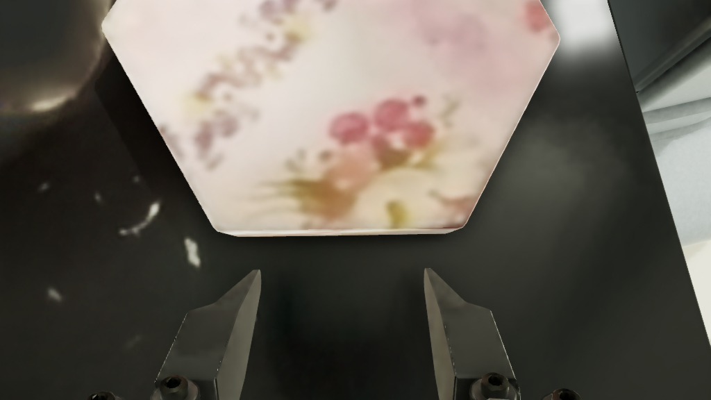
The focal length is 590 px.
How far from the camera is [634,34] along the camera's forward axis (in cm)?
64.0

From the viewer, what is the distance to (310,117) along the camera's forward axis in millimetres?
193

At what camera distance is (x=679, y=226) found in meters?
0.791

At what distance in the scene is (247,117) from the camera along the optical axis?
19.3 cm

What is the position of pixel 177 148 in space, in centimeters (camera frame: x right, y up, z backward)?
(-5.8, 1.7, -19.2)

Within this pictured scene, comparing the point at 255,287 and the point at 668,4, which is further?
the point at 668,4

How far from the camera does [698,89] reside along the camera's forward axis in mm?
649

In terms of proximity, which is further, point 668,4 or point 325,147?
point 668,4

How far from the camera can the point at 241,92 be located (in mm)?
194

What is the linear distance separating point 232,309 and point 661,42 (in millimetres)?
579

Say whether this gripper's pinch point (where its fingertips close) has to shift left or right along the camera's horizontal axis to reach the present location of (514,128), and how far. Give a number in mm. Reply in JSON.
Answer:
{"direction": "right", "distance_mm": 56}

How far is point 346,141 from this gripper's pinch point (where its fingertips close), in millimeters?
42

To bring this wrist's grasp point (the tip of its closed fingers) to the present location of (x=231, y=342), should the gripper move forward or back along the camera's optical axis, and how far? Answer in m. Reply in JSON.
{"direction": "back", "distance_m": 0.045}

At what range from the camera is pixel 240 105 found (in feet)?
0.636

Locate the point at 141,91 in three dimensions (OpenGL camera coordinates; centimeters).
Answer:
(-7.0, 3.6, -19.5)

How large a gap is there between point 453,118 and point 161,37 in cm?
10.0

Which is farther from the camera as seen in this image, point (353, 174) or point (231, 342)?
point (353, 174)

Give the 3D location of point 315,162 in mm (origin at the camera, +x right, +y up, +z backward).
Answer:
(-13, 12, -192)

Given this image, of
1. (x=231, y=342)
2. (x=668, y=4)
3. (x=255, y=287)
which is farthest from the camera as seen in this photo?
(x=668, y=4)

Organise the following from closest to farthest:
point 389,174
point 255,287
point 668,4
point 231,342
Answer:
point 231,342
point 255,287
point 389,174
point 668,4

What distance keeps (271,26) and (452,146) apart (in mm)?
72

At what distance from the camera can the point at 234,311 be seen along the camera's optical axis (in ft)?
0.475

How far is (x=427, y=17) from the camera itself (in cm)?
19.7

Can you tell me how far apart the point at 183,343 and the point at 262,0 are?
119 mm

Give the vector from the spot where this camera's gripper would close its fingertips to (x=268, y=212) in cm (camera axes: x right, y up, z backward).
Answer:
(-2.4, 1.8, -0.9)

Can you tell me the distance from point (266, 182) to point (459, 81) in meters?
0.071

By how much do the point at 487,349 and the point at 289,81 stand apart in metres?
0.109
